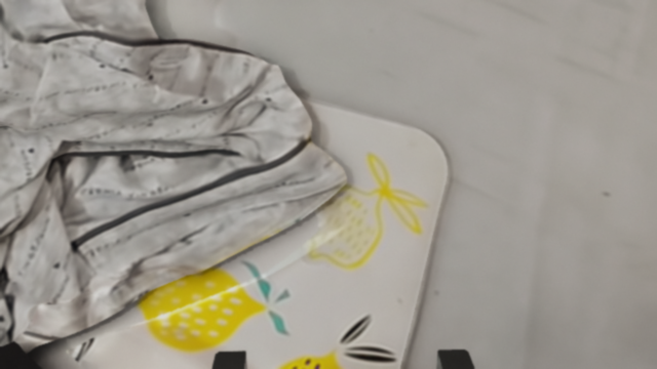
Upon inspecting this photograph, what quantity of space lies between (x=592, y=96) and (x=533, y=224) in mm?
81

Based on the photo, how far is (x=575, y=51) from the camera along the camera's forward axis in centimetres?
38.7

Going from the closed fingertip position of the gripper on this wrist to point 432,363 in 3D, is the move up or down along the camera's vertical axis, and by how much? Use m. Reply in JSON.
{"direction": "down", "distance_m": 0.024}

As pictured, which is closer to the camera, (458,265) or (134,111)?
(458,265)

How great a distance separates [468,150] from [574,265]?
2.81 inches

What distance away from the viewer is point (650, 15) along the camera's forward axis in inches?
15.78

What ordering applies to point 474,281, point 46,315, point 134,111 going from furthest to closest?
point 134,111
point 474,281
point 46,315

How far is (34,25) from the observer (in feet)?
1.217

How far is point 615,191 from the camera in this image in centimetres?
34.8

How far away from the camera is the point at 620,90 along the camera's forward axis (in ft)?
1.234

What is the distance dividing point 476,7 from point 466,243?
13.9cm

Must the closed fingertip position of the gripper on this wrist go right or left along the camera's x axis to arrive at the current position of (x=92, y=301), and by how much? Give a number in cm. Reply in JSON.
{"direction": "left", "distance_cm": 9.9}

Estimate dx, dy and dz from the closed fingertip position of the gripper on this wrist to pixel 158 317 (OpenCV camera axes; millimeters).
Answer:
(-73, 6, 126)

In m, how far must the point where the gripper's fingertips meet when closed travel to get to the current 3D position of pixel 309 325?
0.127

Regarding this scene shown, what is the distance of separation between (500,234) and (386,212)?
0.169 feet

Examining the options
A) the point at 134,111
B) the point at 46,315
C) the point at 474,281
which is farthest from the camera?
the point at 134,111

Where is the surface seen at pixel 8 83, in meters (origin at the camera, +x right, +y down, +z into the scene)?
(-0.149, -0.047, 0.352)

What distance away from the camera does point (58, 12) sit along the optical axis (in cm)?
37.4

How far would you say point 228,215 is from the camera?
0.328 m

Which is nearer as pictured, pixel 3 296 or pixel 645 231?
pixel 3 296

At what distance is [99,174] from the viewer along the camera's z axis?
0.335m

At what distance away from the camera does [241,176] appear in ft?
1.100

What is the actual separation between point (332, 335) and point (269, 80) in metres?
0.128

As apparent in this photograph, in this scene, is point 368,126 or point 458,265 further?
point 368,126

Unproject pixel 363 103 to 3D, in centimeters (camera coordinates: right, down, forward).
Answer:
(1.7, -4.0, 36.8)

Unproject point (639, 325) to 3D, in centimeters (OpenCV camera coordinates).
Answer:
(13.0, 5.9, 31.6)

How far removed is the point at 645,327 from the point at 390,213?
116mm
